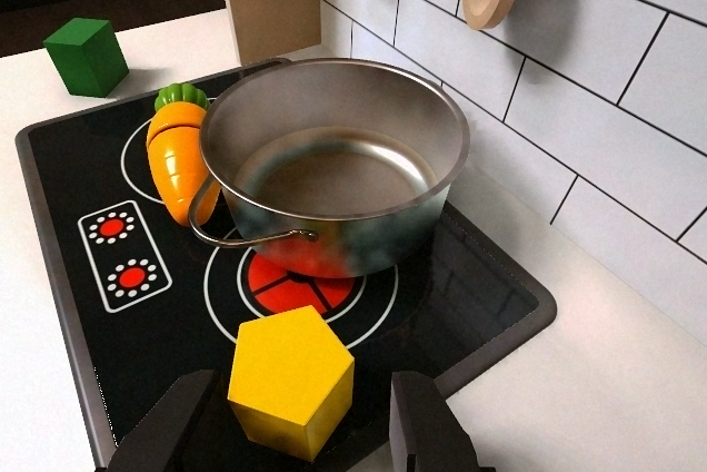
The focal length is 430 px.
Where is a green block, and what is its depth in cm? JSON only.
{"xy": [80, 51], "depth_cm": 27.8}
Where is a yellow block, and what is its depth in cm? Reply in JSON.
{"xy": [306, 400], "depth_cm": 12.6}
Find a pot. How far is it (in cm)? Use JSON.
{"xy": [310, 134], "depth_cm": 26.2}
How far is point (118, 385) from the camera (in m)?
0.17
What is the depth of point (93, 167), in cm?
25.1
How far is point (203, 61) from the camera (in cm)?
33.9
